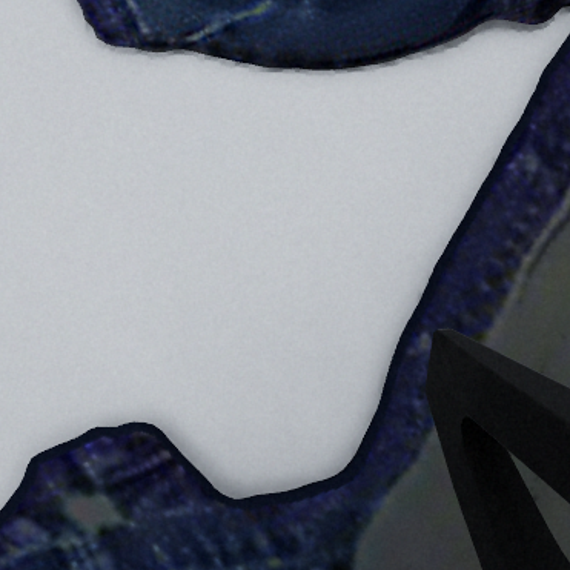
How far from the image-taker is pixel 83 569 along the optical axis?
0.754 feet

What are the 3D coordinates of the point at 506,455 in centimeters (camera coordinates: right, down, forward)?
(3.2, 2.5, 11.1)

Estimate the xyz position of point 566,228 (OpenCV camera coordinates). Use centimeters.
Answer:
(10.2, -2.2, 27.3)

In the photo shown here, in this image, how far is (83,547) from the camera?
23.1cm

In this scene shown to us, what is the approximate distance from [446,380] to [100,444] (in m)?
0.156

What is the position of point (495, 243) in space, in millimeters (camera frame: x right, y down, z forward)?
(76, -16, 268)

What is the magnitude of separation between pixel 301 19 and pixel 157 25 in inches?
2.27

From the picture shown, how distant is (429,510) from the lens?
0.246m

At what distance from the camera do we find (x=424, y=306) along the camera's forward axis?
0.857 ft

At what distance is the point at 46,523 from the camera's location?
231 millimetres

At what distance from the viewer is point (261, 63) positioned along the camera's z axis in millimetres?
272

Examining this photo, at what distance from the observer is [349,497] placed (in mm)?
244

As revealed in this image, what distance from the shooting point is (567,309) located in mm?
265

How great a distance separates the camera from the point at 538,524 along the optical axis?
0.106m
